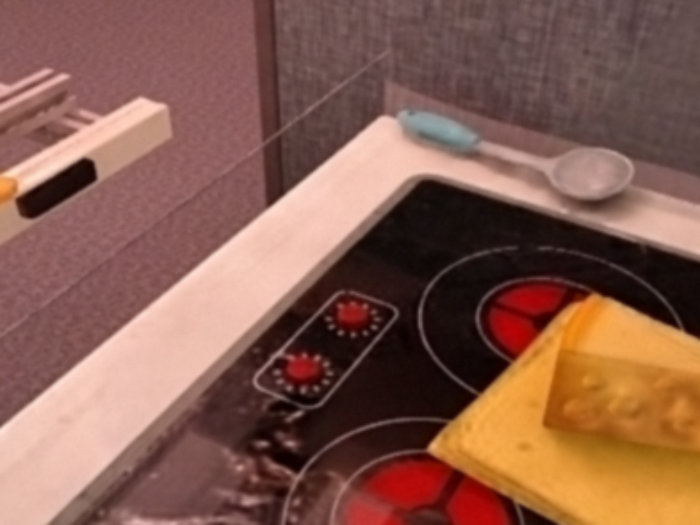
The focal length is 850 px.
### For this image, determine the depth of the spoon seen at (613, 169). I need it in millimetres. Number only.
426

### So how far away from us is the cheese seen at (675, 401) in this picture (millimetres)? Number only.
264

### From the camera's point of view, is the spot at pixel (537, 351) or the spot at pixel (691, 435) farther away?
spot at pixel (537, 351)

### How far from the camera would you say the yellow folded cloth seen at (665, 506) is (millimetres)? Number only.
256

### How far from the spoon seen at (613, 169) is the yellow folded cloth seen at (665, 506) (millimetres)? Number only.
212

